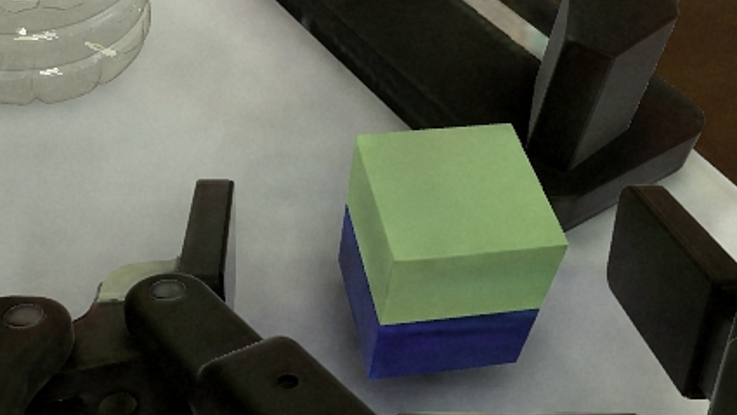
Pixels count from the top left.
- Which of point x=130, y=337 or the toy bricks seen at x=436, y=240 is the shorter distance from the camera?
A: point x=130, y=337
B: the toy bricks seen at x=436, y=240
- A
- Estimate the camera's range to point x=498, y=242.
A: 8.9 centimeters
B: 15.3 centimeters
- B
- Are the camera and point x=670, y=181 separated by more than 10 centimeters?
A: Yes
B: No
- A
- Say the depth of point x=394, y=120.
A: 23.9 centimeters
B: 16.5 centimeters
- A
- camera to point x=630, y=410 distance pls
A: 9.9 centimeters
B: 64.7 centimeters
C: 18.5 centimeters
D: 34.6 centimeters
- C
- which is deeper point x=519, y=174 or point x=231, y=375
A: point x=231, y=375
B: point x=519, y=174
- B
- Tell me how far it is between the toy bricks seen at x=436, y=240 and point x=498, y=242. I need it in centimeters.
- 1.1 centimeters.
